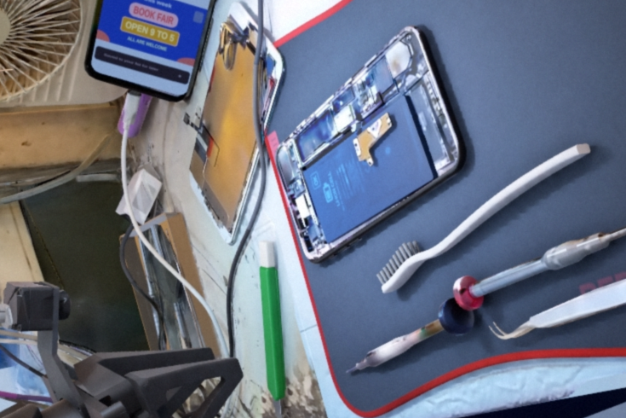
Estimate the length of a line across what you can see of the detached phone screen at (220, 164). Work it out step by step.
Actual span ≈ 13.8 cm
Endpoints: (219, 39), (222, 237)
Apparent span = sqrt((222 - 219)^2 + (237 - 39)^2) = 198 px
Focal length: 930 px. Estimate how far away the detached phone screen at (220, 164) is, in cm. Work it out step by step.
Depth = focal length * actual span / apparent span = 930 * 13.8 / 198 = 64.8 cm
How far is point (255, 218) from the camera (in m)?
0.630
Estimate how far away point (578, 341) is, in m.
0.418
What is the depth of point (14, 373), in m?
0.868
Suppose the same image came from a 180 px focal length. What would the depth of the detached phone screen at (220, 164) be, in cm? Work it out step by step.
Depth = focal length * actual span / apparent span = 180 * 13.8 / 198 = 12.5 cm
